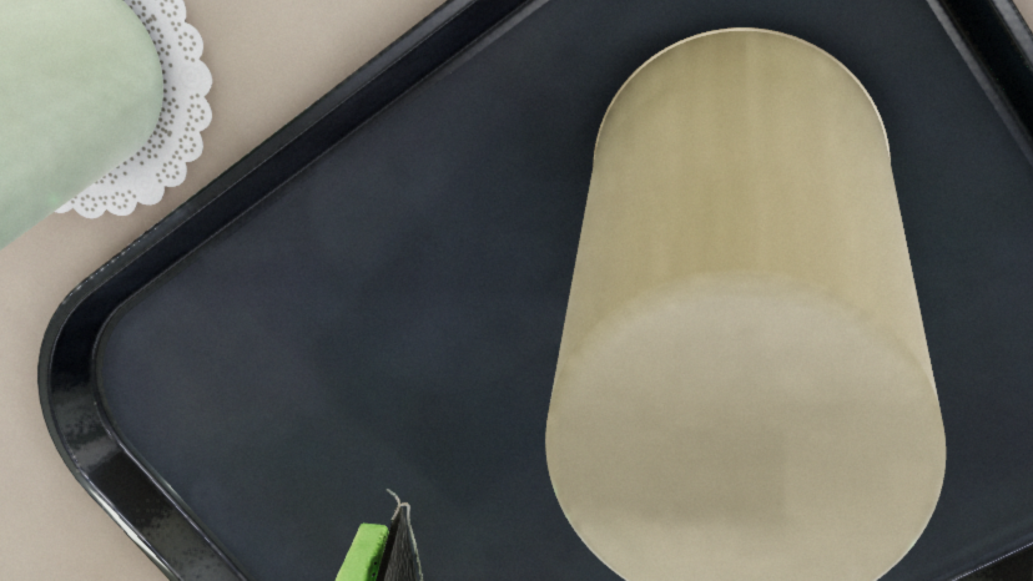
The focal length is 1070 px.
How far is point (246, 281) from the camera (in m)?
0.36
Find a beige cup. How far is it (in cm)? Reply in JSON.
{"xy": [774, 453], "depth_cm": 17.5}
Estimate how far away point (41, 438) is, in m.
0.40
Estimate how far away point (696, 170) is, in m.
0.21
